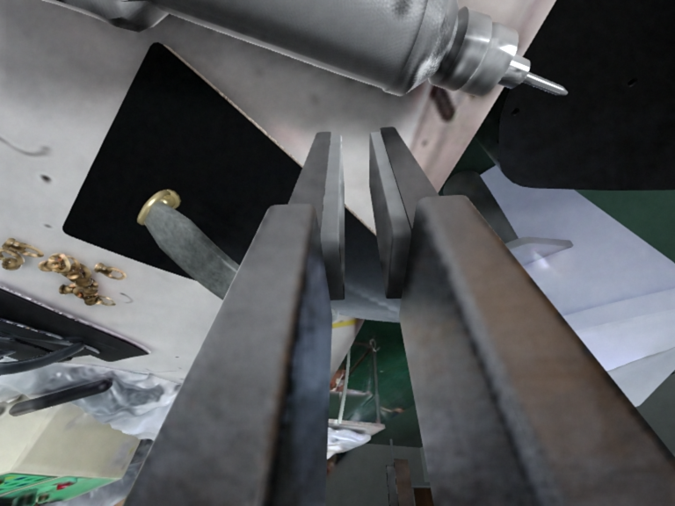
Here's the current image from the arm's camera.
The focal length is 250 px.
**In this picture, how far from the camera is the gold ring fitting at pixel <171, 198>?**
13.0cm

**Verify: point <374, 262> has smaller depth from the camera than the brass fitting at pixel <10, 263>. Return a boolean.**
True

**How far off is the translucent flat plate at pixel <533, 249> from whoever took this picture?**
58.8cm

